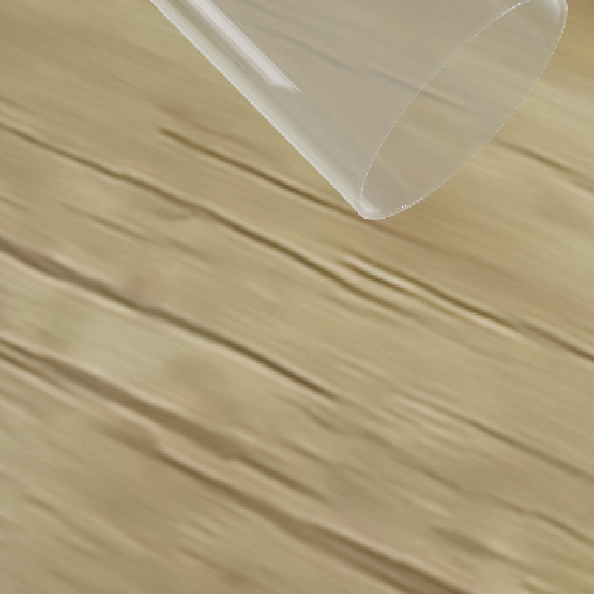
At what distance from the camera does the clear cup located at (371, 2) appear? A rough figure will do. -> I'd estimate 7 inches.
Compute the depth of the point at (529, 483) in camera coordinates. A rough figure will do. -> The camera is 8 inches from the point at (529, 483).
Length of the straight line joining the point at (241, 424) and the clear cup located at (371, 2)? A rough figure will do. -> I'd say 4 inches.
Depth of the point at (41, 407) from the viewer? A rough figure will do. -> It's 9 inches away.
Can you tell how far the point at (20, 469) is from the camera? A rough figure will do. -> It's roughly 9 inches from the lens.
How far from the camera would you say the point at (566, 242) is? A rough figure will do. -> Depth: 9 inches.
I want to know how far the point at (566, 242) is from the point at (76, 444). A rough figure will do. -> roughly 5 inches
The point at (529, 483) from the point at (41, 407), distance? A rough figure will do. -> I get 5 inches.
